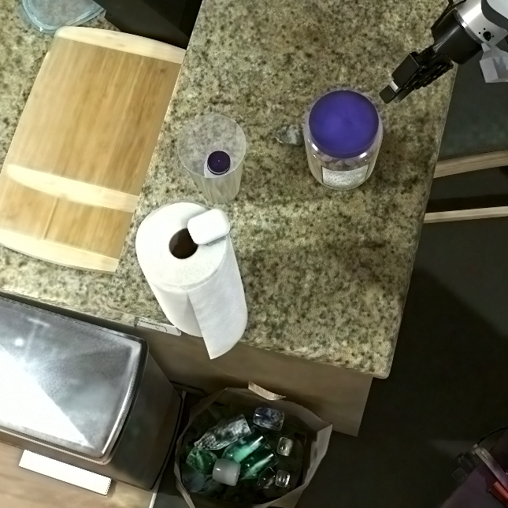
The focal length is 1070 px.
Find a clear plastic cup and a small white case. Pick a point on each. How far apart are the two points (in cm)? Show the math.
Clear plastic cup: pixel (222, 134), depth ≈ 179.7 cm
Small white case: pixel (202, 234), depth ≈ 155.8 cm
Difference across the image ≈ 16.5 cm
Depth difference = 179.7 − 155.8 = 23.9 cm
Distance = √(difference across the image² + depth difference²) = √(16.5² + 23.9²) = 29.0 cm
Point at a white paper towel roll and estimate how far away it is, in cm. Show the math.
Pixel: (209, 293)
Edges: (156, 298), (236, 258)
Span in the image = √((236 − 156)² + (298 − 258)²) = 89 px
Actual span ≈ 13.5 cm
Depth = focal length × actual span ÷ span in the image = 1070 × 13.5 ÷ 89 = 162.3 cm
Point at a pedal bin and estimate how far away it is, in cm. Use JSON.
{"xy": [91, 409], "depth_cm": 210.0}
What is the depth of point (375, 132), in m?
1.725
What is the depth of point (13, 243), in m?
2.002
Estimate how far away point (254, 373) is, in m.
2.253
